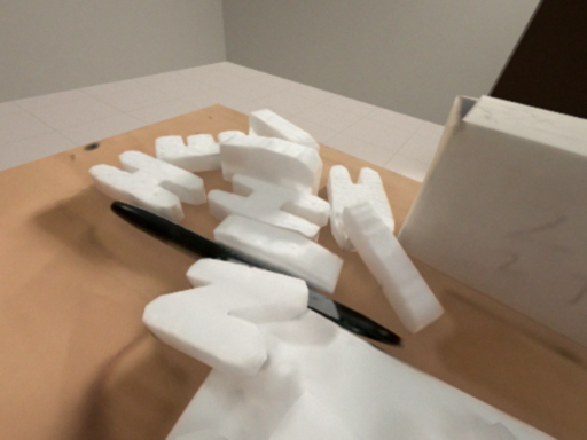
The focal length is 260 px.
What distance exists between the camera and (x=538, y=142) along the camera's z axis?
8.9 centimetres

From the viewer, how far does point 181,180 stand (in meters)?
0.15

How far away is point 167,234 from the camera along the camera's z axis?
12.5 cm

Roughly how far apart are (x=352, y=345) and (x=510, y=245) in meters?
0.08

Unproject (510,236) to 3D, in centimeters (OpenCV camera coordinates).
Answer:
(8.9, 0.7, 10.8)

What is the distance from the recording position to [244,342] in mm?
75

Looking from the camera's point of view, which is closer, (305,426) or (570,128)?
(305,426)

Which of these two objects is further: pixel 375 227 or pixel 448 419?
pixel 375 227

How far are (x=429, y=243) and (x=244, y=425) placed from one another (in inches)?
4.31

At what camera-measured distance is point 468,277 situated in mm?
127

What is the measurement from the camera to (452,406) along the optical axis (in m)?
0.08

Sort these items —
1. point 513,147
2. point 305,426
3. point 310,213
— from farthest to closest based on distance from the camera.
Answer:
point 310,213 → point 513,147 → point 305,426

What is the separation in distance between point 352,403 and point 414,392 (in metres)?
0.02

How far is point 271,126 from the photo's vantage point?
174 millimetres

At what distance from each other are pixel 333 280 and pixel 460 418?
0.06 meters

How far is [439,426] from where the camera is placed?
77 mm

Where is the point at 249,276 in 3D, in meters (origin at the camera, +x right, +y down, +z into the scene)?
(-0.016, 0.021, 0.097)

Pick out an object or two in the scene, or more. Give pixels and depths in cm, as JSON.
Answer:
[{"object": "white rectangular bar", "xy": [368, 235], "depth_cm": 11.9}]
